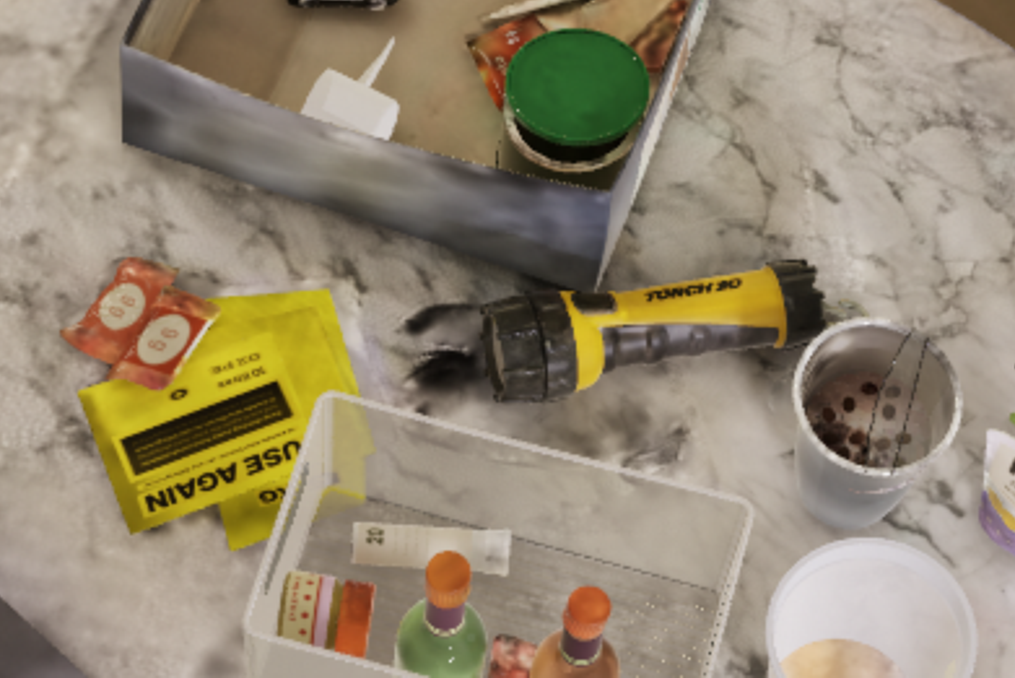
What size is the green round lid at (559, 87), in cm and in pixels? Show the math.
Actual size ~ 8.8 cm
Endpoints: (504, 87), (648, 87)
Size in the image = 648 - 504 = 144 px
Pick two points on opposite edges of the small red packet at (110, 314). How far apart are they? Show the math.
Actual size ~ 7.2 cm
Endpoints: (83, 352), (150, 260)
Size in the image = sqrt((150 - 83)**2 + (352 - 260)**2) = 114 px
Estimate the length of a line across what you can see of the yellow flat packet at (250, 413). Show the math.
Actual size ~ 15.6 cm
Endpoints: (104, 467), (353, 376)
Size in the image = sqrt((353 - 104)**2 + (467 - 376)**2) = 265 px
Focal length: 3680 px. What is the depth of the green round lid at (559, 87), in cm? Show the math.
Depth = focal length * actual size / size in the image = 3680 * 8.8 / 144 = 224.9 cm
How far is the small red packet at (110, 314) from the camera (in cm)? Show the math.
Depth = focal length * actual size / size in the image = 3680 * 7.2 / 114 = 232.4 cm
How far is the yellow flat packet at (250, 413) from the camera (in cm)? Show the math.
Depth = focal length * actual size / size in the image = 3680 * 15.6 / 265 = 216.6 cm
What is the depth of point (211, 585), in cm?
212.7
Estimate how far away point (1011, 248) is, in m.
2.303
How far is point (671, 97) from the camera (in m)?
2.296
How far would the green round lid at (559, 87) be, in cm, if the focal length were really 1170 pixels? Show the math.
Depth = focal length * actual size / size in the image = 1170 * 8.8 / 144 = 71.5 cm
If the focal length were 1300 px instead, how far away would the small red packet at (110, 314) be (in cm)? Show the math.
Depth = focal length * actual size / size in the image = 1300 * 7.2 / 114 = 82.1 cm
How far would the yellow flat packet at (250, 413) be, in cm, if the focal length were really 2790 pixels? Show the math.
Depth = focal length * actual size / size in the image = 2790 * 15.6 / 265 = 164.2 cm
